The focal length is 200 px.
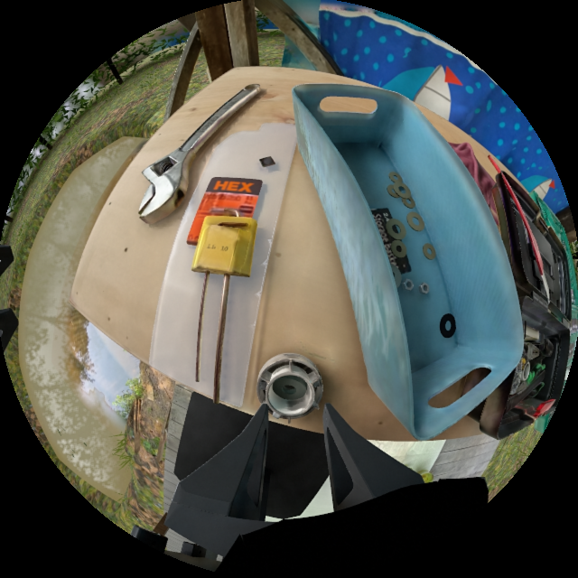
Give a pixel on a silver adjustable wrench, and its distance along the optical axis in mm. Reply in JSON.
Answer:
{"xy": [160, 197], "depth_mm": 159}

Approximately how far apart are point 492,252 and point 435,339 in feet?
0.313

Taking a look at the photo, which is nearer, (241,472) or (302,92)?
(241,472)

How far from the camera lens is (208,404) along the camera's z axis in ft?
1.962

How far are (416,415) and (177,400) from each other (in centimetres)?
111.4

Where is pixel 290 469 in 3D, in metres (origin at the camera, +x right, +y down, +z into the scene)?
(0.005, 0.686, 0.552)

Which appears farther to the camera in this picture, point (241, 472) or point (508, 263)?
point (508, 263)

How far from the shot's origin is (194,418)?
585mm

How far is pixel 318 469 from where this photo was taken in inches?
21.70

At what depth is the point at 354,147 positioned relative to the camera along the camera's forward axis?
0.622ft

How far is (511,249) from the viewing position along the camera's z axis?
10.5 cm

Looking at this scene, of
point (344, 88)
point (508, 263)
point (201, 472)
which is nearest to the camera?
point (201, 472)

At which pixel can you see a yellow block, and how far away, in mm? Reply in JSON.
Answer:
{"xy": [225, 242], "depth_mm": 147}

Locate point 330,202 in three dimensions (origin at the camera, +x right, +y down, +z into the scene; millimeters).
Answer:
(32, -67, 144)

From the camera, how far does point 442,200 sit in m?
0.138

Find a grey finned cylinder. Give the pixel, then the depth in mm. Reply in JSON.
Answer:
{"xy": [284, 359], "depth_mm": 133}

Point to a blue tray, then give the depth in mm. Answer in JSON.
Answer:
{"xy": [488, 327], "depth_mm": 112}

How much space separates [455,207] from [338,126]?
146mm

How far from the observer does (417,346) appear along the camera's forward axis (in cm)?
15.1

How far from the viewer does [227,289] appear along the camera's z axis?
148mm

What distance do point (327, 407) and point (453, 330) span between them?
155 millimetres
